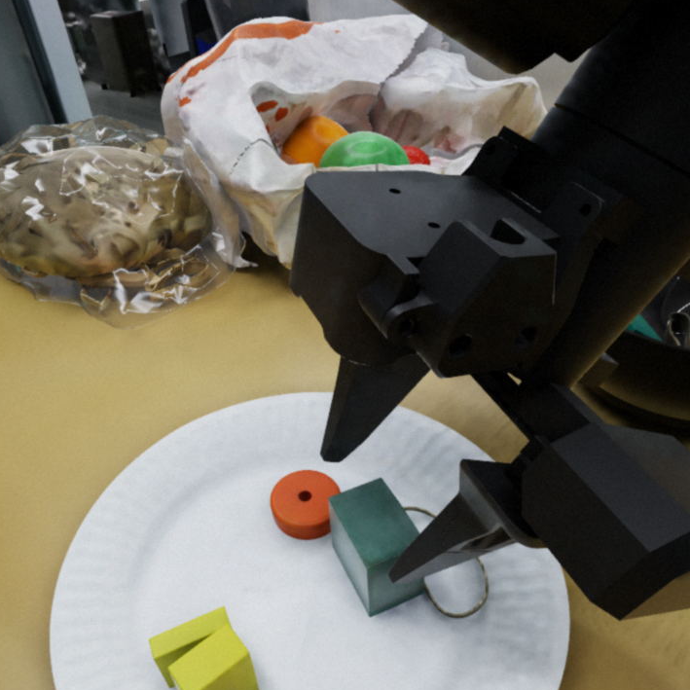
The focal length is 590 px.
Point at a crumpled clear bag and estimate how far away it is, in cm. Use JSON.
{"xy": [149, 228], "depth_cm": 45.1}
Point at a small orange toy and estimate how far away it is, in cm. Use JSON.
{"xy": [294, 505], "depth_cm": 29.5}
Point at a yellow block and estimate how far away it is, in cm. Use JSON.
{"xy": [202, 673], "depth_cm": 21.6}
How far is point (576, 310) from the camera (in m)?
0.17
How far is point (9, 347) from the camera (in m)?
0.45
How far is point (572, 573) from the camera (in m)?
0.14
